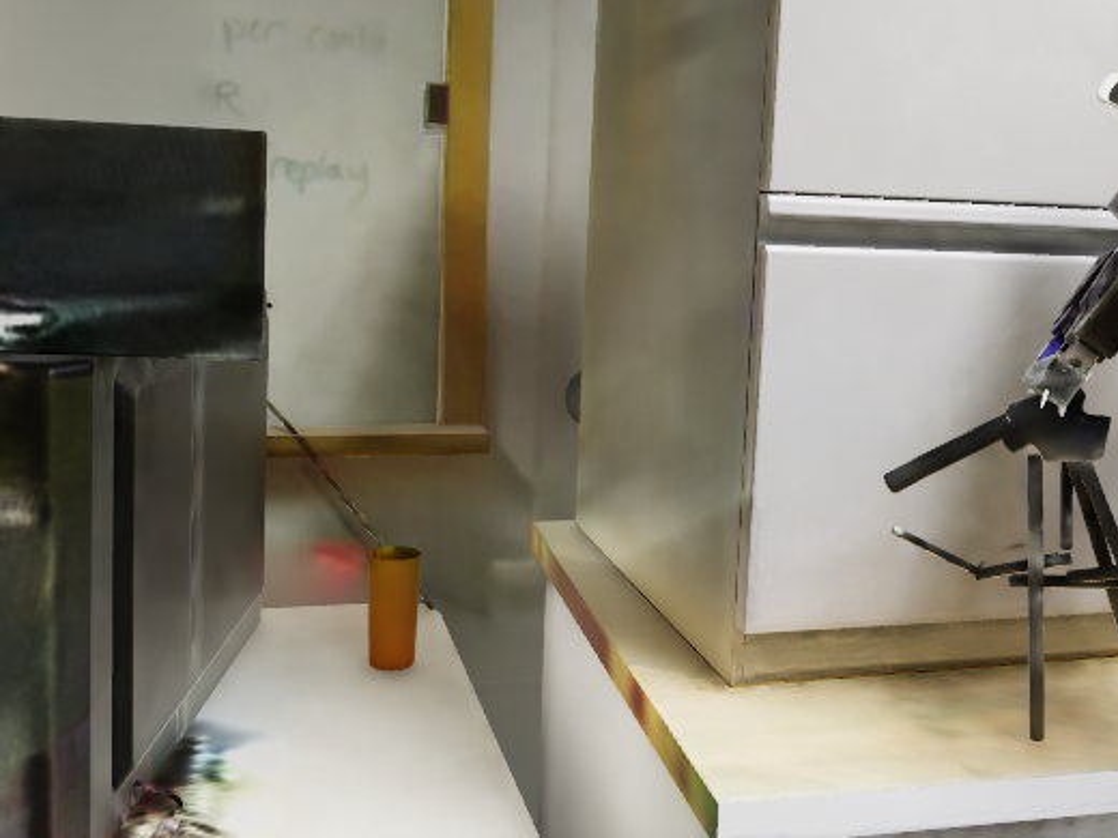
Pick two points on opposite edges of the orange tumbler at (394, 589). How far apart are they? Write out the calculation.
True span: about 13.0 cm
Opposite edges: (394, 545), (394, 669)
Apparent span = 669 - 545 = 124 px
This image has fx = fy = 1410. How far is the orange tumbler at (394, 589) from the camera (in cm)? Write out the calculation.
Distance from the camera = focal length * true span / apparent span = 1410 * 13.0 / 124 = 147.8 cm
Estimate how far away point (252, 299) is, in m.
1.033
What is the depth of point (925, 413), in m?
0.994
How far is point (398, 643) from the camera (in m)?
1.483
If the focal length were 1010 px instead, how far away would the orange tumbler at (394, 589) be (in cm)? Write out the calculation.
Distance from the camera = focal length * true span / apparent span = 1010 * 13.0 / 124 = 105.9 cm
